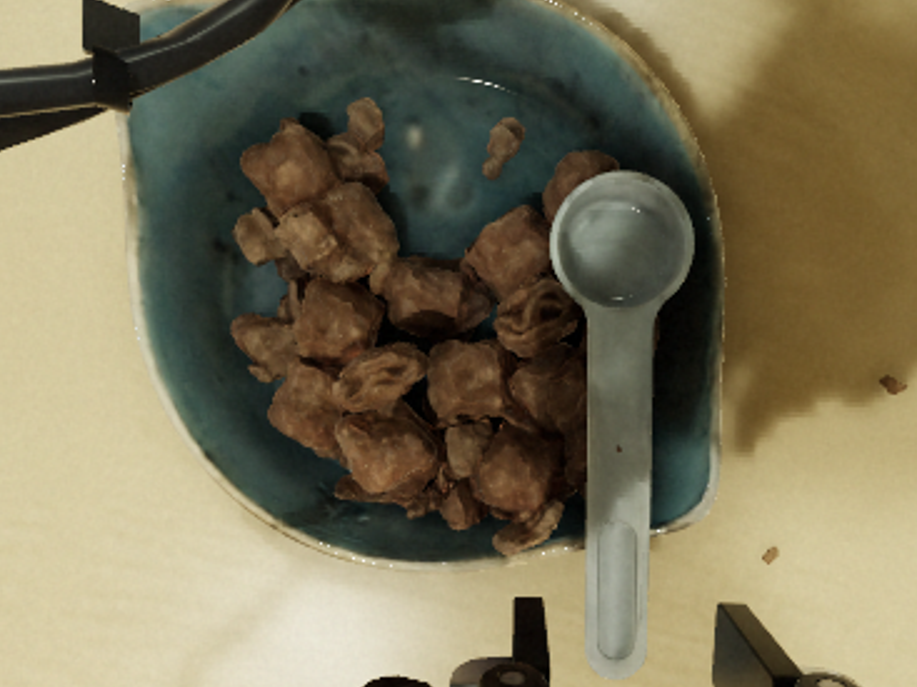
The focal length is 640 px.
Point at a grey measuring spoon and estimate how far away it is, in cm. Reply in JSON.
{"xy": [613, 263], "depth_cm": 20.3}
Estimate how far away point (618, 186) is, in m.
0.194
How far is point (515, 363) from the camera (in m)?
0.220
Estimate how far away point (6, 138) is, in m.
0.076
